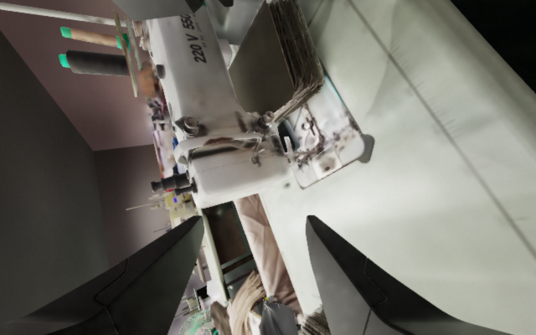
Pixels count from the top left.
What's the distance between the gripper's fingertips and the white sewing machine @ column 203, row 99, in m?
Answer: 0.200 m
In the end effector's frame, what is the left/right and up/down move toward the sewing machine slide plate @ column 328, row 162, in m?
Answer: right: 0.113 m, down: 0.050 m
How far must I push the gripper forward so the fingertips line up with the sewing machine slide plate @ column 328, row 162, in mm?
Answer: 235 mm
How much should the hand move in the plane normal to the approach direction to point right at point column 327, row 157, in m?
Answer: right: 0.111 m, down: 0.040 m
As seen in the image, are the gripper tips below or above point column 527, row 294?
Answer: above
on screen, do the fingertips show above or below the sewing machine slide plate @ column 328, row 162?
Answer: below
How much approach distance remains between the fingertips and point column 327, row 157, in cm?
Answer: 23.8 cm
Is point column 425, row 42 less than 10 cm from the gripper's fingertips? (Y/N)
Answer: N
